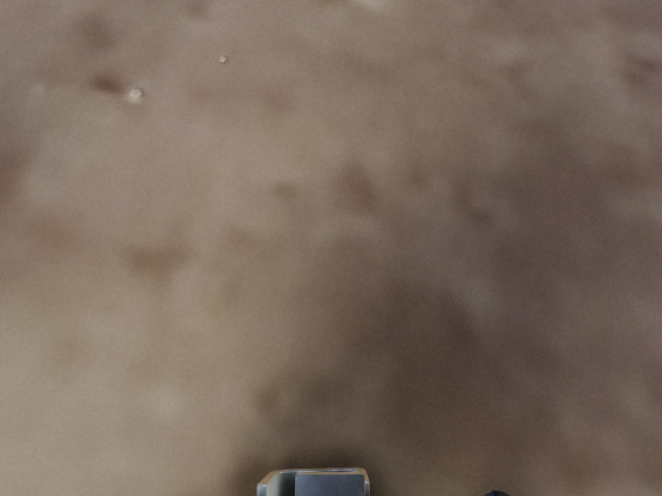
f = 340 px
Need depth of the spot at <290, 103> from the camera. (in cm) 14.9 centimeters
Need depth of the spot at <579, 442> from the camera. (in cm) 9.4 centimeters
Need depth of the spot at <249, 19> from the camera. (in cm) 17.1 centimeters
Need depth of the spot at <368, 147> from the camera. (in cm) 13.8 centimeters
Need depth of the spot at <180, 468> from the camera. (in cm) 9.6 centimeters
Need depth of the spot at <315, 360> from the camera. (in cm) 10.6 centimeters
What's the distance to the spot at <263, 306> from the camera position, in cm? 11.4 centimeters
